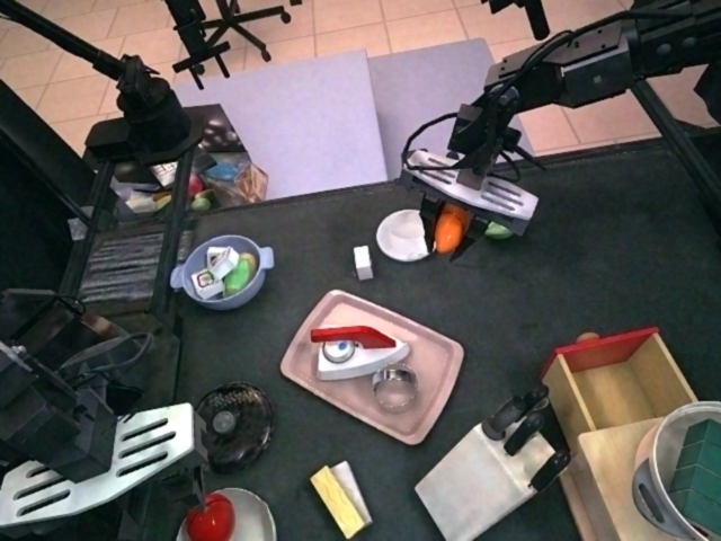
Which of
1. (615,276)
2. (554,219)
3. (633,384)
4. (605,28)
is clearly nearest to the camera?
(605,28)

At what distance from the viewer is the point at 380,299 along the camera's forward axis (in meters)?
0.668

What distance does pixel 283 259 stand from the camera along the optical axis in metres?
0.732

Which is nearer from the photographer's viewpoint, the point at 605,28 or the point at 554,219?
the point at 605,28

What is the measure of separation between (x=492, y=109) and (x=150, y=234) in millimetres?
639

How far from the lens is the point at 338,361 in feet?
1.943

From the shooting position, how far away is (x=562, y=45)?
1.237 ft

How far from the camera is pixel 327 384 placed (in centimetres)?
60.7

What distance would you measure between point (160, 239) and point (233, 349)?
0.274 meters

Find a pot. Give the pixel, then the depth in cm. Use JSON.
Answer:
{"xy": [651, 453], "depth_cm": 36.9}

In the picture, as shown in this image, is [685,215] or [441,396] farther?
[685,215]

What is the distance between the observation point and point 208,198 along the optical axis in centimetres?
117.8

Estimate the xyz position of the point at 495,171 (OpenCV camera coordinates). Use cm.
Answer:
(22.9, -16.8, 77.3)

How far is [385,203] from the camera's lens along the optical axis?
76.7 cm

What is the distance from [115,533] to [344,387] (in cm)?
29.4

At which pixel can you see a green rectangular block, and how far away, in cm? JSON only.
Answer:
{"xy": [683, 482], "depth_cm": 37.7}

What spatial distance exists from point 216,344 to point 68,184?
47.5cm

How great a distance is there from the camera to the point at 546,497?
1.654 feet

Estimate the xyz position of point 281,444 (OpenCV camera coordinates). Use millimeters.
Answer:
(-100, 220, 574)
